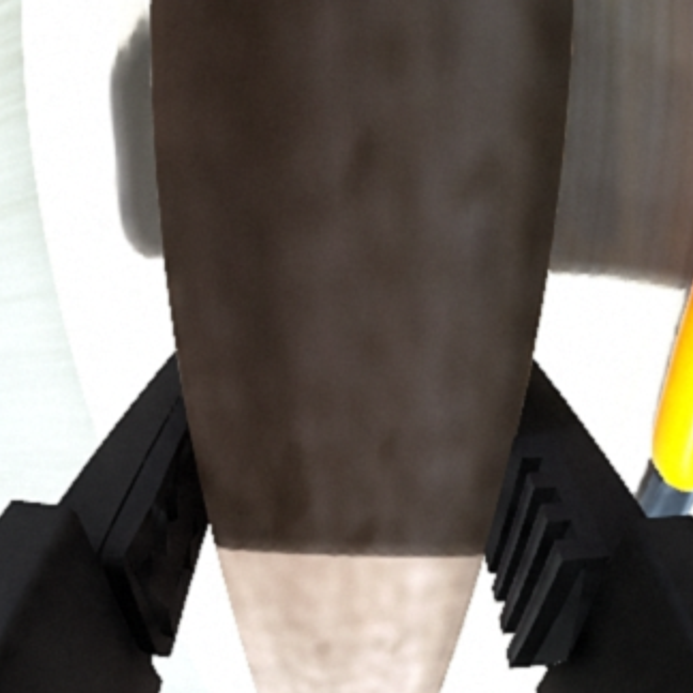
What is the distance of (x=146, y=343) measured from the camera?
0.11m

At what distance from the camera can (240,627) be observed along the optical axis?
5.9 centimetres

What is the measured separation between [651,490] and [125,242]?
0.14 m

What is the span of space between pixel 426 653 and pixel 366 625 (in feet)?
0.04

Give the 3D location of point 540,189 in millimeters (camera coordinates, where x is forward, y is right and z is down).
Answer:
(35, 14, -12)

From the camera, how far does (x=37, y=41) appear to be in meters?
0.08

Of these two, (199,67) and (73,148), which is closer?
(199,67)

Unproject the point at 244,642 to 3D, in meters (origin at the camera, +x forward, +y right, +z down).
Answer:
(0.060, -0.014, 0.041)

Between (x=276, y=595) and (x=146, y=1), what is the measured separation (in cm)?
10.4

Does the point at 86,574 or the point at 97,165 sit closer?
the point at 86,574

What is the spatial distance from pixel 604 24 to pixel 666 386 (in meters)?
0.08

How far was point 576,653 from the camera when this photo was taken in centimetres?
3.2

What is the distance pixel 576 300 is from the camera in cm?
10.0

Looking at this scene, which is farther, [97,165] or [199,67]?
[97,165]

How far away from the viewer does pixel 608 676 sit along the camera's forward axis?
0.03 m

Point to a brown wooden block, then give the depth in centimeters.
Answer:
(341, 257), 3.8 centimeters

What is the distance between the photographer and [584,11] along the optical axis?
2.91 inches

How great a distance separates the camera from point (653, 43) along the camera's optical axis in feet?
0.25
